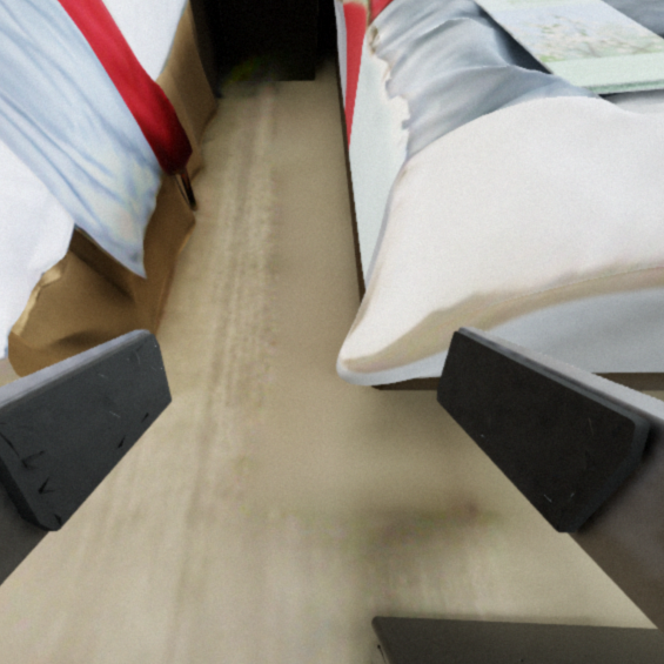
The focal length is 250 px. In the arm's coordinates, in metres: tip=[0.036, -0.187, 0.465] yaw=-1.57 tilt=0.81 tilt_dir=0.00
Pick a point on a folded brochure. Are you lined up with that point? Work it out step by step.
Folded brochure: at (629, 87)
Spot straight below the gripper: (301, 450)
Gap right in the picture ≈ 0.271 m
Gap up in the picture ≈ 0.262 m
Picture right, in the arm's axes = (cos(yaw), sin(yaw)) = (cos(-1.57), sin(-1.57)) = (0.001, -1.000)
Picture up, in the arm's axes = (-sin(yaw), cos(yaw)) = (1.000, 0.001)
Move = gap right * picture right + gap up * picture up = 0.271 * (0.001, -1.000) + 0.262 * (1.000, 0.001) = (0.262, -0.271) m
New position = tip + move = (0.036, -0.187) + (0.262, -0.271) = (0.298, -0.458) m
Length of the move = sqrt(0.262^2 + (-0.271)^2) = 0.377 m
Lined up (within 0.02 m)? 0.377 >= 0.02, so no
